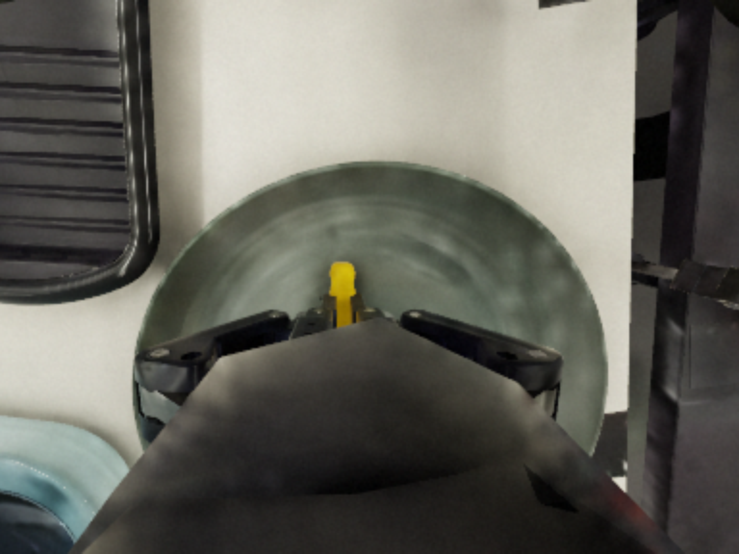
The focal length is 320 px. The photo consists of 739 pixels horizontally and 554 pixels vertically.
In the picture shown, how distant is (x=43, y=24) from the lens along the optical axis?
0.491 feet

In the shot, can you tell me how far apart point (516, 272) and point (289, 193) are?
0.131 meters

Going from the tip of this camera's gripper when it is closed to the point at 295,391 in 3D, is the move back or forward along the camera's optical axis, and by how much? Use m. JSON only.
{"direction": "back", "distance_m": 0.153}

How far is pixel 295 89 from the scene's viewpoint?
0.565 ft

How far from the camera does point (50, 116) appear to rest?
0.157 m

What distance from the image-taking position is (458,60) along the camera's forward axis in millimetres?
179

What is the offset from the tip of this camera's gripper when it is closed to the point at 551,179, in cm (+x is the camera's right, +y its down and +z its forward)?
(11.8, -7.5, 1.1)

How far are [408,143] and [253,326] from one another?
0.132 meters

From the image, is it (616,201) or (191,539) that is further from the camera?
(616,201)

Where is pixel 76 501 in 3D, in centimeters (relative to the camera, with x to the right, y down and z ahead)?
(-16.0, 12.2, 15.8)

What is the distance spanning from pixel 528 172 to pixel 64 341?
0.979ft

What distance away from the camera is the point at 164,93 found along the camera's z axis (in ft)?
0.541

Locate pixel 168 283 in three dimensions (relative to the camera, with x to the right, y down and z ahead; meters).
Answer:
(-0.100, 0.004, 0.149)

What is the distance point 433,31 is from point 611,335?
20.7 cm

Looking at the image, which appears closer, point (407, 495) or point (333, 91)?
point (407, 495)

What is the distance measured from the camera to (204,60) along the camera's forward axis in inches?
6.47

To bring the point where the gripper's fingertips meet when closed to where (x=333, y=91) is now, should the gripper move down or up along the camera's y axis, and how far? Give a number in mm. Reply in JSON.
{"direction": "up", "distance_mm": 121}

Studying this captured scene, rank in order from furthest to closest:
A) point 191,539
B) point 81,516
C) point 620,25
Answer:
point 620,25, point 81,516, point 191,539

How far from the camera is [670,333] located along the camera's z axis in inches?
9.04

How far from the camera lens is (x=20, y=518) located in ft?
0.509

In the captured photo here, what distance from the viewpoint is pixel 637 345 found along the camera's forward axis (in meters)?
1.077

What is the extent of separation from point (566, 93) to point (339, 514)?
0.230 meters

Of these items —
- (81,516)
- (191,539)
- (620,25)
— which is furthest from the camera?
(620,25)

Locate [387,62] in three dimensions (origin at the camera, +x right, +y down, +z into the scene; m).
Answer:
(0.008, -0.115, 0.175)

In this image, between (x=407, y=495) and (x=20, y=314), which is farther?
(x=20, y=314)

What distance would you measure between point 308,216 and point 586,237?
16.3cm

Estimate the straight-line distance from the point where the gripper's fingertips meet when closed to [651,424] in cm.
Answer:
23.9
